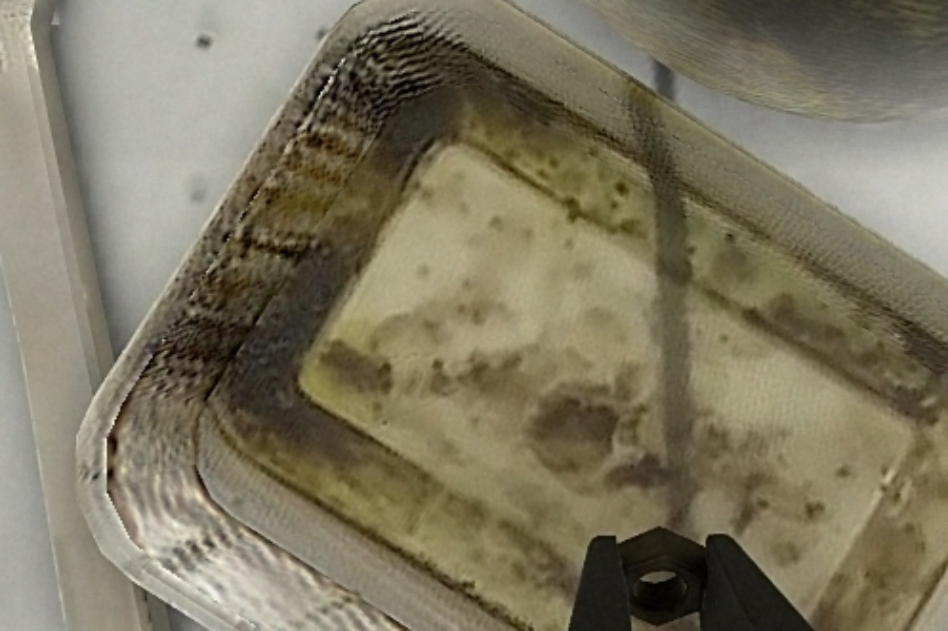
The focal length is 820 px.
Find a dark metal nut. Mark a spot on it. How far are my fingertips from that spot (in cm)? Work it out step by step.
Where the fingertips would meet: at (657, 565), depth ~ 11.5 cm
Dark metal nut: at (672, 603), depth ~ 11.4 cm
Forward = object depth - fingertip depth = 11.4 - 11.5 = -0.1 cm
Right of the fingertips ~ 0.2 cm
Down from the fingertips ~ 0.5 cm
Distance = sqrt(forward**2 + right**2 + down**2) = sqrt((-0.1)**2 + 0.2**2 + 0.5**2) = 0.5 cm
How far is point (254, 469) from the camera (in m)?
0.167
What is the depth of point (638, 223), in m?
0.167
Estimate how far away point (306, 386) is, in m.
0.167
